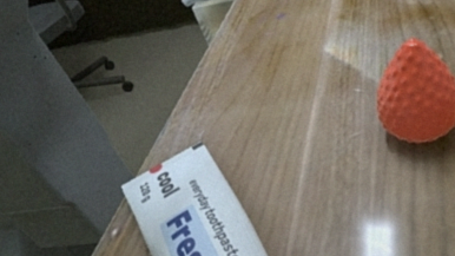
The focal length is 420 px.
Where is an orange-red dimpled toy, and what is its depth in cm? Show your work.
Location: (408, 83)
Edges: (385, 128), (447, 66)
Apparent span = √((447 - 385)² + (128 - 66)²) = 88 px
Actual span ≈ 4.2 cm
Depth = focal length · actual span / apparent span = 420 · 4.2 / 88 = 20.0 cm
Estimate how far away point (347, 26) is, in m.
0.331
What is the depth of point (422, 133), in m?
0.201
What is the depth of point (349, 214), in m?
0.195
